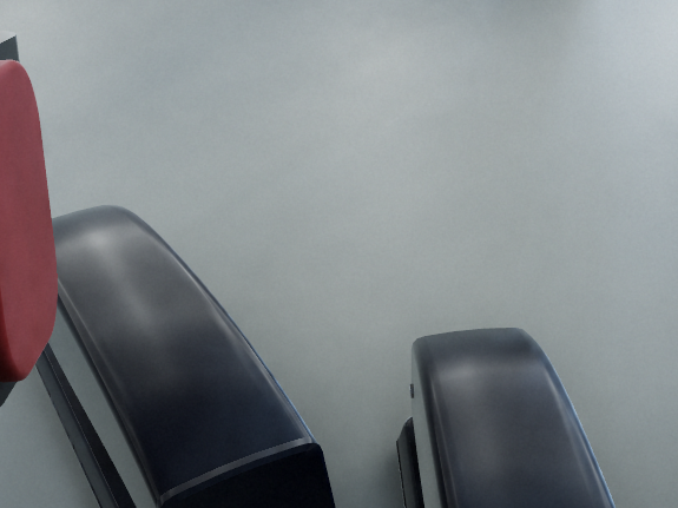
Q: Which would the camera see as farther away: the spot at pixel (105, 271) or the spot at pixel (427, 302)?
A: the spot at pixel (427, 302)
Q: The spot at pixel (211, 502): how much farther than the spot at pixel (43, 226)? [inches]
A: 1.6 inches
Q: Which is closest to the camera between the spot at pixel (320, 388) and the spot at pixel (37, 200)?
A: the spot at pixel (37, 200)
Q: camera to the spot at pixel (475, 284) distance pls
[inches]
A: 12.6 inches
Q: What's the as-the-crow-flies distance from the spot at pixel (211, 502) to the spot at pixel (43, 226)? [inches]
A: 2.4 inches
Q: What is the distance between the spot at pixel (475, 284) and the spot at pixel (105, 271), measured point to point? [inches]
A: 4.1 inches
